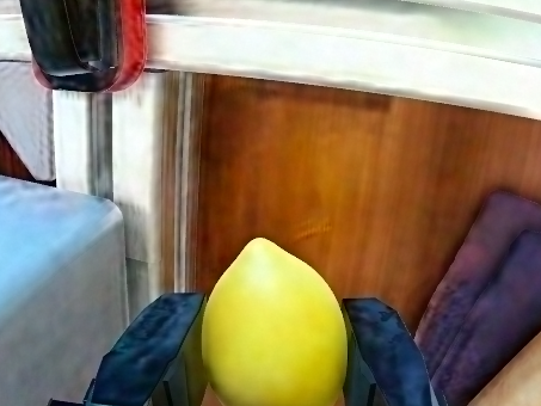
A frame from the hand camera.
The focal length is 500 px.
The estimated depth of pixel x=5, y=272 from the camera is 10.1 cm.
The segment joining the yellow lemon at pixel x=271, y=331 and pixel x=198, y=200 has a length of 8.3 cm.
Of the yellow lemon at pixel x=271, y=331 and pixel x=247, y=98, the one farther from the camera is pixel x=247, y=98.
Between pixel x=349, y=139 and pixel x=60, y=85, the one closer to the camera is pixel x=60, y=85.
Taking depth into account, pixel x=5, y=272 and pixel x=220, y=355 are 5.5 cm apart.
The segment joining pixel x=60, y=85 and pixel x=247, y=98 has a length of 6.4 cm.
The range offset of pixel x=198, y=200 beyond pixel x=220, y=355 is 6.7 cm.
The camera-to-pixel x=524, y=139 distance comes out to 14.8 cm.
